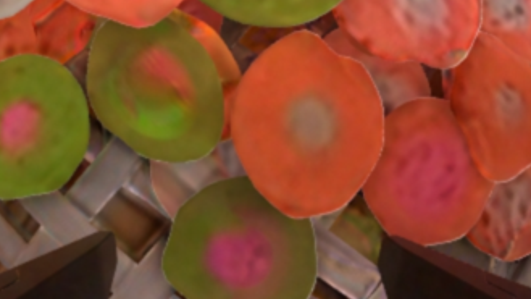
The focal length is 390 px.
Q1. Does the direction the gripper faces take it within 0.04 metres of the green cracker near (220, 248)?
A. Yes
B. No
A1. A

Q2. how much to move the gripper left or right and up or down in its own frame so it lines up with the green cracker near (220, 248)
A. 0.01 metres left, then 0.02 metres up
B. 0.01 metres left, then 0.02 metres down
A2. B

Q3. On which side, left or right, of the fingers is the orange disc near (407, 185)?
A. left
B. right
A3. B

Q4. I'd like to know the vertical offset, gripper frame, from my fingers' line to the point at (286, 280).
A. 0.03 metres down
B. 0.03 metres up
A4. A

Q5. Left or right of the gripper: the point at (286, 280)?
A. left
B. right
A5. B

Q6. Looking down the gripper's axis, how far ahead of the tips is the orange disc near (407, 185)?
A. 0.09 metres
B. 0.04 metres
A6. B

